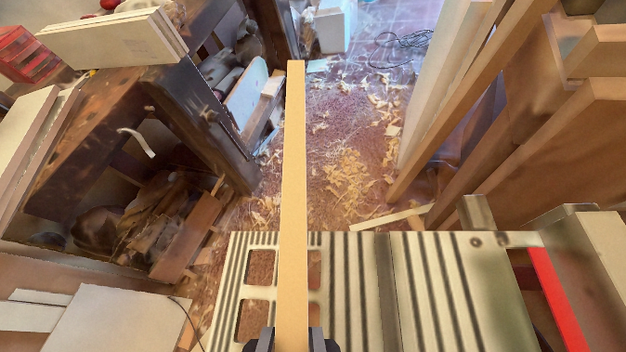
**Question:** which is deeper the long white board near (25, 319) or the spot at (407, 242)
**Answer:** My answer is the long white board near (25, 319).

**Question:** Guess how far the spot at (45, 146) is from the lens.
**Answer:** 51.0 centimetres or so.

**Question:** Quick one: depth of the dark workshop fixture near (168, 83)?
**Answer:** Estimated at 64.8 centimetres.

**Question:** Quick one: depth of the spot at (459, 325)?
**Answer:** I'd say 21.3 centimetres.

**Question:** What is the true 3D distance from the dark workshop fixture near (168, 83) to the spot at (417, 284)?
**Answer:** Estimated: 77.0 centimetres.

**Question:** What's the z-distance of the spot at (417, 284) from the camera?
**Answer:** It's 23.5 centimetres away.

